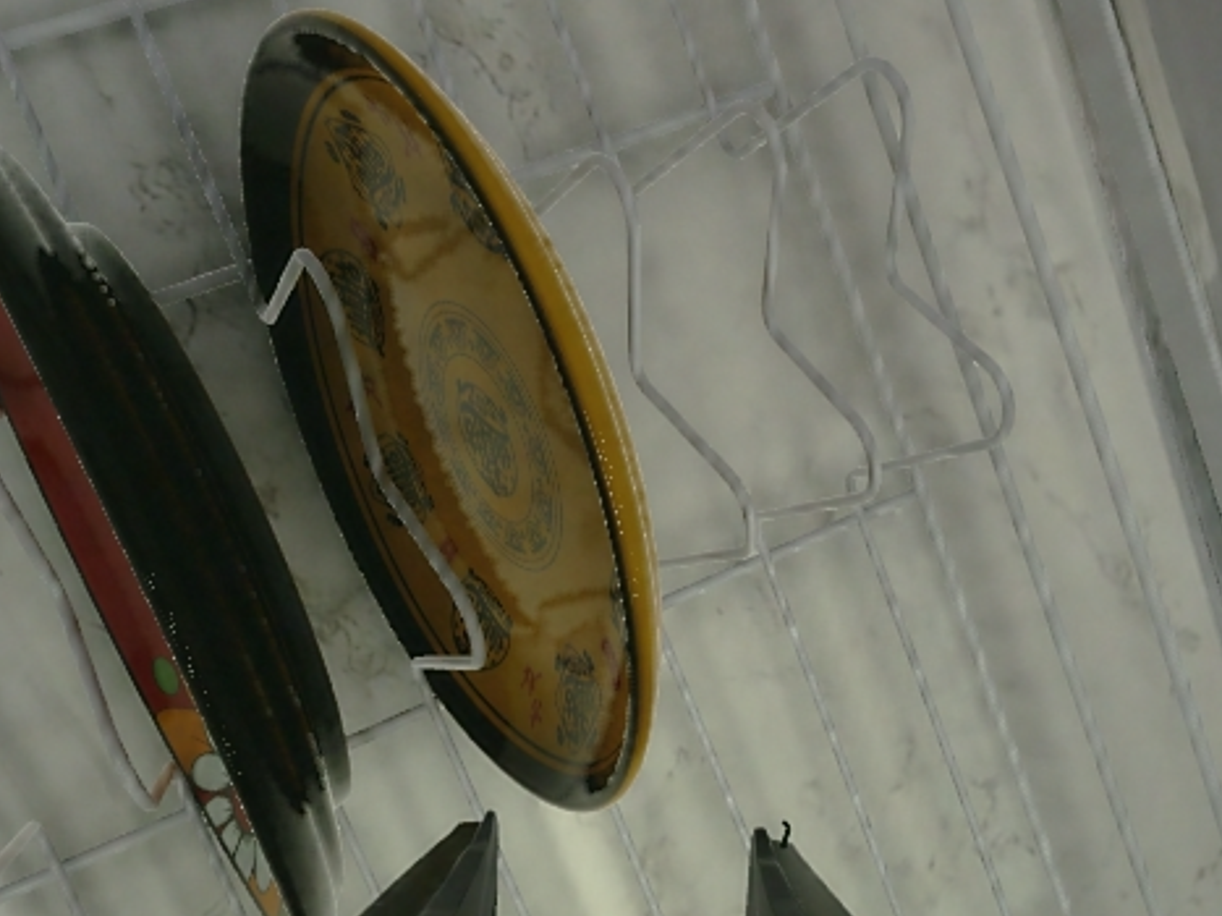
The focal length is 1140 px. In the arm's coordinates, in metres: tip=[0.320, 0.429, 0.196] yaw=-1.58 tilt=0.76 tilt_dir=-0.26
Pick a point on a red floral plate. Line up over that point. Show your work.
Red floral plate: at (226, 713)
Where the gripper would land: (511, 679)
Offset right in the image ≈ -0.047 m
Offset up in the image ≈ 0.011 m (as if seen from straight overhead; perspective puts the point's pixel below the landing spot)
Image right, in the arm's axes = (cos(yaw), sin(yaw)) = (cos(-1.58), sin(-1.58)) = (-0.009, -1.000)
Image up, in the arm's axes = (-sin(yaw), cos(yaw)) = (1.000, -0.009)
Move = offset right × image right + offset up × image up = -0.047 × (-0.009, -1.000) + 0.011 × (1.000, -0.009) = (0.011, 0.047) m
New position = tip + move = (0.320, 0.429) + (0.011, 0.047) = (0.331, 0.476) m
Distance to move = √(0.011² + 0.047²) = 0.048 m
Lined up before moving (within 0.02 m)? 0.048 ≥ 0.02, so no
